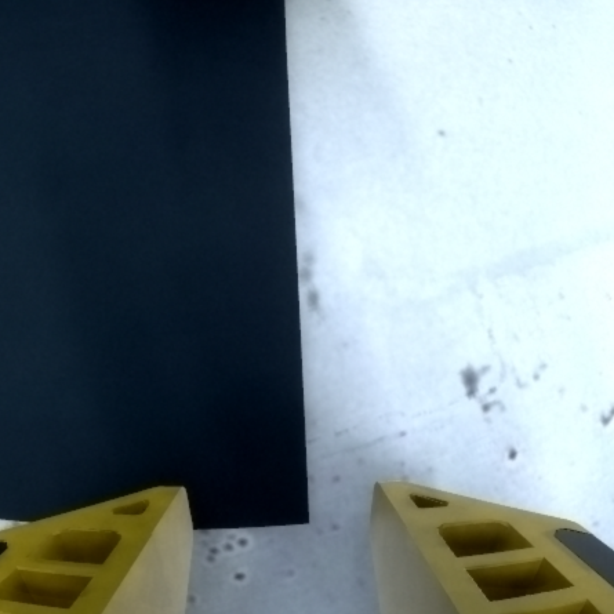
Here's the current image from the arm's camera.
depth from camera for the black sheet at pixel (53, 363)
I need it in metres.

Maybe 0.127 m.

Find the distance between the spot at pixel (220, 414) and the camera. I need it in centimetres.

Depth: 12.7 cm.

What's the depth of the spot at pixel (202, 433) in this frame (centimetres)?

12.6 cm from the camera.

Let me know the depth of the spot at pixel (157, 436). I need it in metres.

Around 0.126 m.

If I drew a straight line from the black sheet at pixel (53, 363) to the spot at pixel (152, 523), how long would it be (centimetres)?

7.5 cm or so.

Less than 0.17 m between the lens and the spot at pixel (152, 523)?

yes

